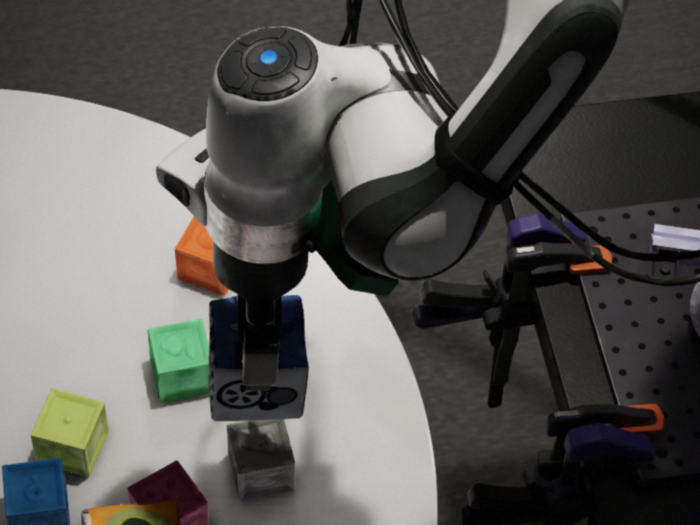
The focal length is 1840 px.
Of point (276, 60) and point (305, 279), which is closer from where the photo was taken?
point (276, 60)

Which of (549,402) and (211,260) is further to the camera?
(549,402)

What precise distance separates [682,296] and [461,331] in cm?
99.1

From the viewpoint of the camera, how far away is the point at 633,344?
172.6cm

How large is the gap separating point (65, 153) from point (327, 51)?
73.7 cm

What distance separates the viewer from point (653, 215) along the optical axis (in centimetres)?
181.7

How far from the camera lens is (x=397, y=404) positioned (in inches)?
70.61

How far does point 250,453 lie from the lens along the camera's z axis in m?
1.699

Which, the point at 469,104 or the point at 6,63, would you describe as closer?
the point at 469,104

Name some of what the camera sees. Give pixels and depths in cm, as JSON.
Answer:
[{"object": "grey cube", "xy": [266, 474], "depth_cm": 170.2}, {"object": "yellow green cube", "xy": [77, 425], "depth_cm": 170.8}]

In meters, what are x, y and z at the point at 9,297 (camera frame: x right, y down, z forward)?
(-0.343, 0.035, 1.852)

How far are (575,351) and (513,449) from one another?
90.3 centimetres

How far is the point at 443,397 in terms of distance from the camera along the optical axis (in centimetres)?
266.7

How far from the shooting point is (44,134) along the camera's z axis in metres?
1.980

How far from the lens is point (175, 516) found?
1539 millimetres

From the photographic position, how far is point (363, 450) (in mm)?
1761

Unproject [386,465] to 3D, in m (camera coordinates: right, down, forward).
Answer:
(0.034, 0.193, 1.753)

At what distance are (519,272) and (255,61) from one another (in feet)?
1.870
